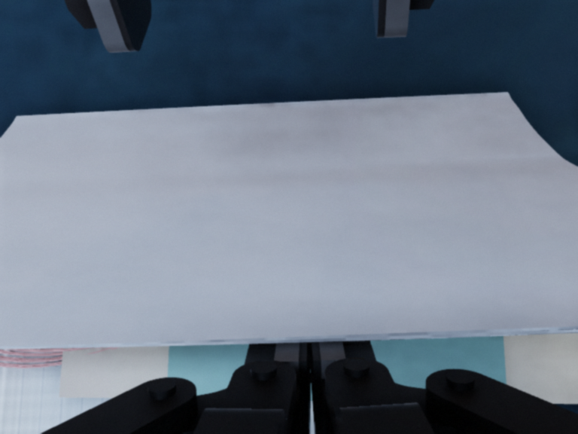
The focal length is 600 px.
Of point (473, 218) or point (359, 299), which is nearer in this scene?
point (359, 299)

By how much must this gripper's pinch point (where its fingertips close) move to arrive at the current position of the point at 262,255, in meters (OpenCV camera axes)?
(-0.012, -0.023, 0.002)

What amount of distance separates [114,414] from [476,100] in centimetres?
20.1

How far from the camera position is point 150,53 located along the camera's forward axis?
282 millimetres

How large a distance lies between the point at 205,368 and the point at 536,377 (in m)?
0.126

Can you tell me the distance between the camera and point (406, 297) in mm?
136

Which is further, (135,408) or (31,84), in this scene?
(31,84)

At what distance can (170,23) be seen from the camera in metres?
0.286

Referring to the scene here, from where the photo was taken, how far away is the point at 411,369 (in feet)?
0.756

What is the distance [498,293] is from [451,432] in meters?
0.043

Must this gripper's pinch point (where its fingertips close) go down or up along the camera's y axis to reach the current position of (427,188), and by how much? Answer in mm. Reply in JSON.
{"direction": "up", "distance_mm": 42}

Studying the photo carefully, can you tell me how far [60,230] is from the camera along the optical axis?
0.566 feet

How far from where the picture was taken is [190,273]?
0.148m

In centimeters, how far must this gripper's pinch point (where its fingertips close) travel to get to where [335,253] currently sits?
2.5

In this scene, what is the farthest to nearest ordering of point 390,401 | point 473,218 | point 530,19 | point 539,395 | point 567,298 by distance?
point 530,19
point 539,395
point 473,218
point 567,298
point 390,401

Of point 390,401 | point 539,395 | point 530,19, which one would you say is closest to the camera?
point 390,401

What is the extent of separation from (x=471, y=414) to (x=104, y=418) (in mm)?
61

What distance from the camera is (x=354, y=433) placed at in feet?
0.276

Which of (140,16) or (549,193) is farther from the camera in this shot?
(549,193)

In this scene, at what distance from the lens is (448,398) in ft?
0.334

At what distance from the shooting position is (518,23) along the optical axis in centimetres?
27.9

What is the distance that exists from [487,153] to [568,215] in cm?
5.2

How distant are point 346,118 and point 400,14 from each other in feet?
0.367

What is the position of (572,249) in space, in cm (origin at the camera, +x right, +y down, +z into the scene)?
(7.0, 0.8, 14.9)

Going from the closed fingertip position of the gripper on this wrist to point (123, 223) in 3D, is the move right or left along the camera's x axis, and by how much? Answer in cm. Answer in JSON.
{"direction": "left", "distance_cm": 5.3}

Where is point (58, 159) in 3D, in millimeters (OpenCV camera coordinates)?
(-86, -21, 224)

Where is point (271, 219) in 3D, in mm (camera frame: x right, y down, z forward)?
(-5, 1, 171)
